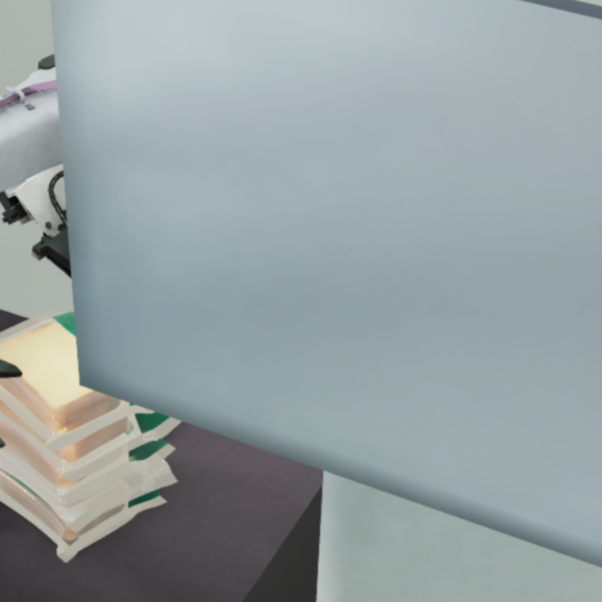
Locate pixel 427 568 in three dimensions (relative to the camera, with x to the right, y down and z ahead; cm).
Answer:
(8.5, 17.9, 154.7)

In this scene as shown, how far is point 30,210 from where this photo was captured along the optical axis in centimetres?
188.7

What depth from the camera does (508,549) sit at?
151.4 cm

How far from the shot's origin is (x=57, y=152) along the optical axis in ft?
5.61

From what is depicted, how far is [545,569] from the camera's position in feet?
4.94

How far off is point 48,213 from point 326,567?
45.8cm

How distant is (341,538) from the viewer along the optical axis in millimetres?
1569

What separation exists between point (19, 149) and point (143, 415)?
0.31 m

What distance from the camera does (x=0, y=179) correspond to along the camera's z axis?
1671 millimetres

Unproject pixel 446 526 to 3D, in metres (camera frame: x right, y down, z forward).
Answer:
(0.096, 0.148, 1.528)

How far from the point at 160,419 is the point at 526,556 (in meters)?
0.48

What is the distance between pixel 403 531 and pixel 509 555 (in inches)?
2.96

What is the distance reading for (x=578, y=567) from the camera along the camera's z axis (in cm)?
149.5

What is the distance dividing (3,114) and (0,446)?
0.31 m

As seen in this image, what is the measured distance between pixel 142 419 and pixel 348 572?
1.209 feet

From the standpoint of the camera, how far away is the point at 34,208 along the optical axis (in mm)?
1889

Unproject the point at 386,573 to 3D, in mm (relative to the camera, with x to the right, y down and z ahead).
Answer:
(58, 184, 1563)

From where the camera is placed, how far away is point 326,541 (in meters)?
1.57
